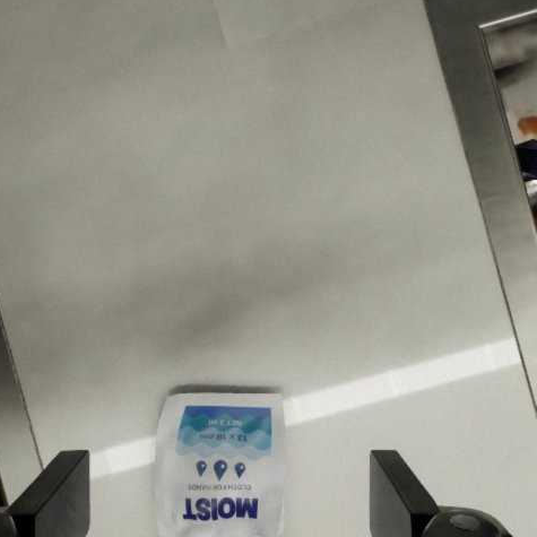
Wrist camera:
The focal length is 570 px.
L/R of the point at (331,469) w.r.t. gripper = Right.
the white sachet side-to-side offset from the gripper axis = Left: 0.3 centimetres.
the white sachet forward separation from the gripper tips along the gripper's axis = 5.2 centimetres.
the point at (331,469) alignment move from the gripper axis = Right: 3.6 centimetres, then down: 2.1 centimetres.
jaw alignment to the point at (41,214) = Left: 7.2 centimetres, then up: 7.4 centimetres.
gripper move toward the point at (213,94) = Left: 0.8 centimetres, then up: 11.8 centimetres, then forward: 5.9 centimetres.
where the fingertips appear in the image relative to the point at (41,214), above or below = Below.
